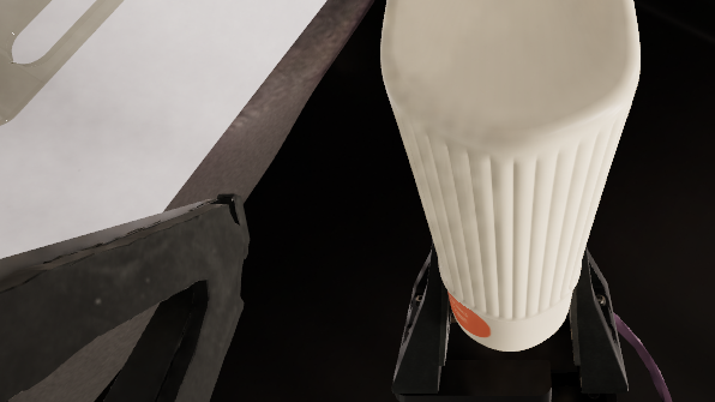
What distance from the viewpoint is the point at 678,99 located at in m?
1.214

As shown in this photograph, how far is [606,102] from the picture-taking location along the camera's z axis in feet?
0.346

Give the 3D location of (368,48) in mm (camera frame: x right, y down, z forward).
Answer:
(36, -408, 1599)

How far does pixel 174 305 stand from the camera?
0.097 m

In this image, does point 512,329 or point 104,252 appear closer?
point 104,252

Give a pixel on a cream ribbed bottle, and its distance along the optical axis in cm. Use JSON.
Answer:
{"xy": [514, 118], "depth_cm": 10.9}

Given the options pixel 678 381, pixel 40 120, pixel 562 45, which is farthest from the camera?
pixel 678 381

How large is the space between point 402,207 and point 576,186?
54.41 inches

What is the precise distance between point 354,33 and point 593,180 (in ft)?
5.127

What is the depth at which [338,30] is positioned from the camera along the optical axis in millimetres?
1583

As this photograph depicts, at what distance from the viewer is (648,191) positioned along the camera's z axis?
1.242 m

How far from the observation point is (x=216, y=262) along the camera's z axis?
9.7 cm

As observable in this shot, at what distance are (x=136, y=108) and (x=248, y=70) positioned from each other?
0.100 metres

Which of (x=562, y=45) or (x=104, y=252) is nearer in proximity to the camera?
(x=104, y=252)

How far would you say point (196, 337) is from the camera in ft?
0.308

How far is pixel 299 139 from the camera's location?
1.664 m

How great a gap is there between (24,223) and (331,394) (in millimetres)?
1117

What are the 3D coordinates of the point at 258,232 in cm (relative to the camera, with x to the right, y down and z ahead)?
(-23.3, 7.1, 168.3)
